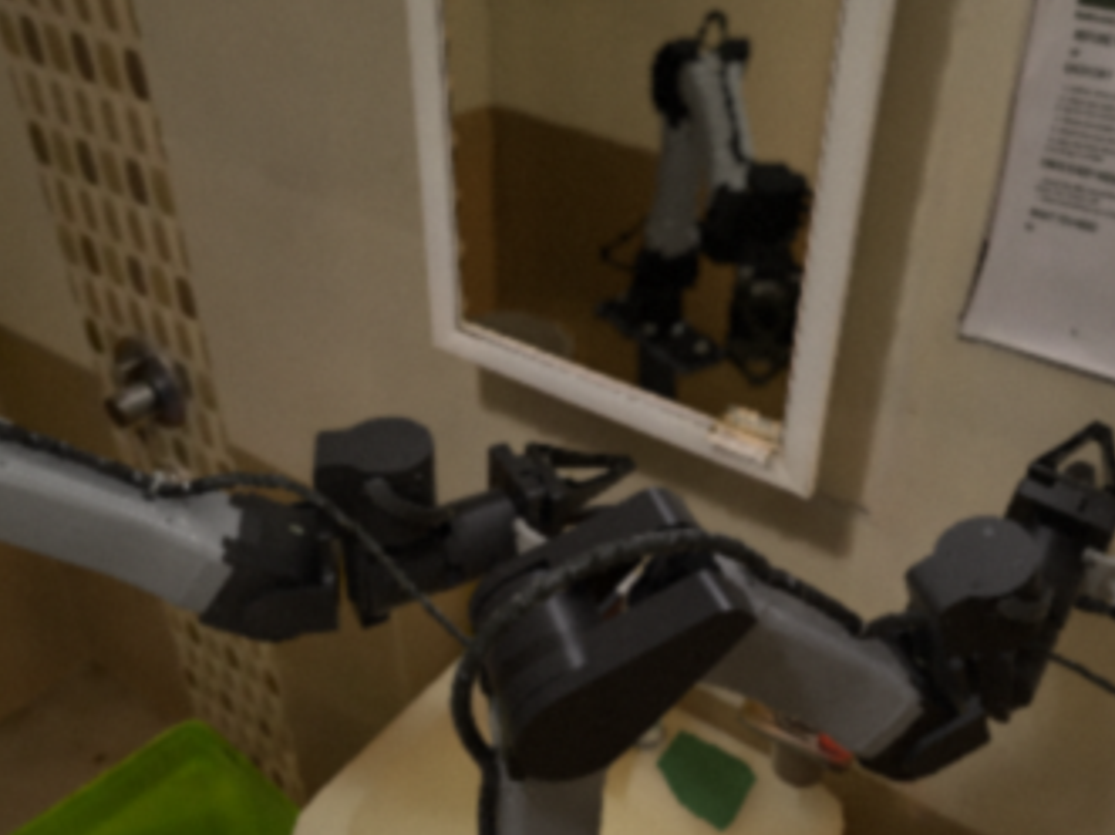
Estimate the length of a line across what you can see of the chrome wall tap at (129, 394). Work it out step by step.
Real span ≈ 11.6 cm
Edges: (104, 408), (174, 371)
Span in pixels = √((174 - 104)² + (408 - 371)²) = 79 px
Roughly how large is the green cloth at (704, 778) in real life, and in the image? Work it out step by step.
Real span ≈ 10.2 cm
Edges: (663, 753), (743, 803)
Span in pixels = √((743 - 663)² + (803 - 753)²) = 94 px
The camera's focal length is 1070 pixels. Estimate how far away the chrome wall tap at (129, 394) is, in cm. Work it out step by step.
Distance = focal length · real span / span in pixels = 1070 · 11.6 / 79 = 157.1 cm
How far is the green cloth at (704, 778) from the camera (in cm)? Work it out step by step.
Distance = focal length · real span / span in pixels = 1070 · 10.2 / 94 = 116.1 cm
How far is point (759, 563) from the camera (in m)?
0.519
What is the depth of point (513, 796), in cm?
53.5
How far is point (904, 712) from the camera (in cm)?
60.3
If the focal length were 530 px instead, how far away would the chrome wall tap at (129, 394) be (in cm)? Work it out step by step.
Distance = focal length · real span / span in pixels = 530 · 11.6 / 79 = 77.8 cm
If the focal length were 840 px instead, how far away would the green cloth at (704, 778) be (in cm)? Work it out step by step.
Distance = focal length · real span / span in pixels = 840 · 10.2 / 94 = 91.1 cm
